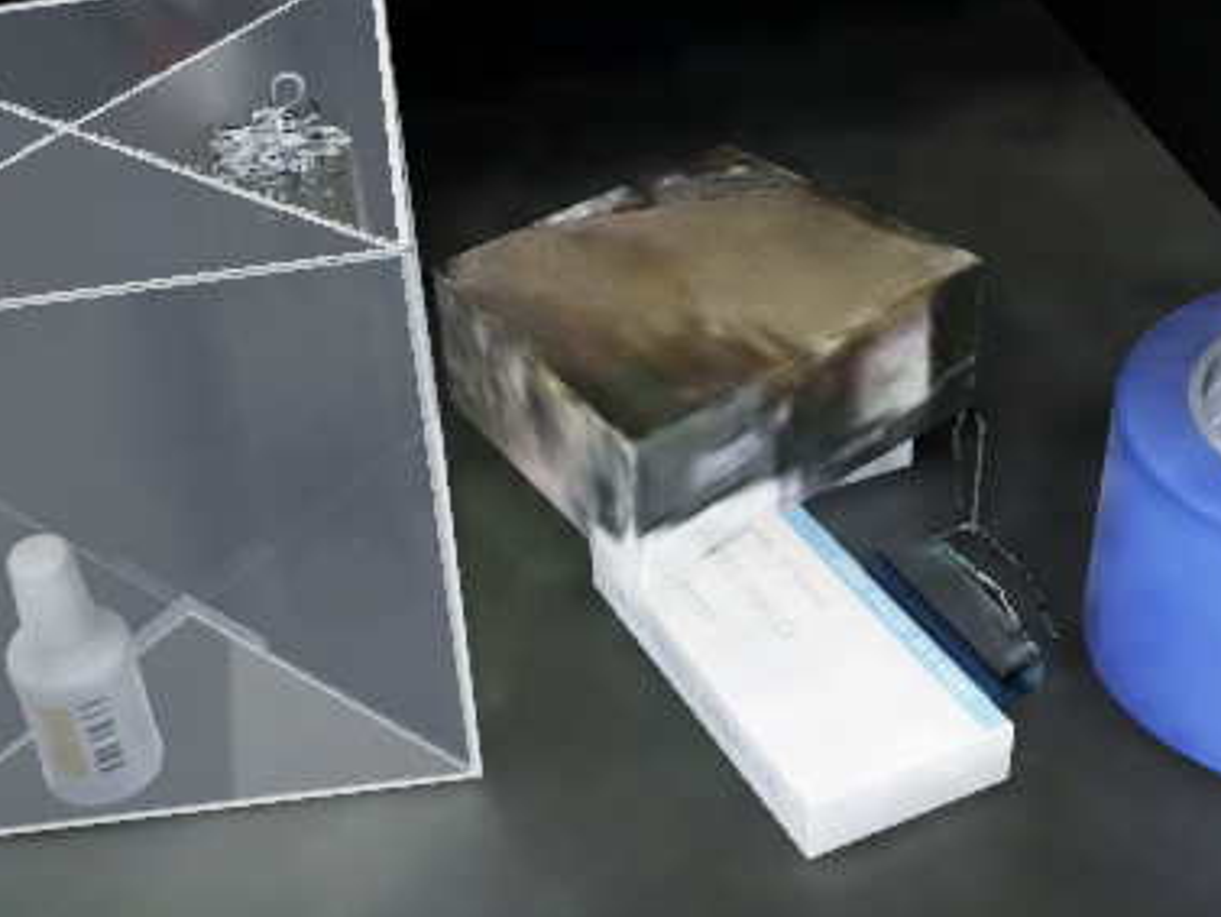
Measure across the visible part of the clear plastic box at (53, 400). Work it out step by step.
Actual span ≈ 21.4 cm
Endpoints: (3, 3), (108, 822)
Span in pixels = sqrt((108 - 3)^2 + (822 - 3)^2) = 826 px
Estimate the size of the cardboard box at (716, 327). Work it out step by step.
Actual span ≈ 12.4 cm
Endpoints: (502, 450), (899, 223)
Span in pixels = sqrt((899 - 502)^2 + (450 - 223)^2) = 457 px
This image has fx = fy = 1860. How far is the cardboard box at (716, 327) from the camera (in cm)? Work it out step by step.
Distance = focal length * actual span / span in pixels = 1860 * 12.4 / 457 = 50.5 cm
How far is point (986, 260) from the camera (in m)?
0.607
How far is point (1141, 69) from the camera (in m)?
0.661
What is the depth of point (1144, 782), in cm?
43.2
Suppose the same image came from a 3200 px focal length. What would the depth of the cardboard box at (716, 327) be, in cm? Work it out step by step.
Distance = focal length * actual span / span in pixels = 3200 * 12.4 / 457 = 86.8 cm
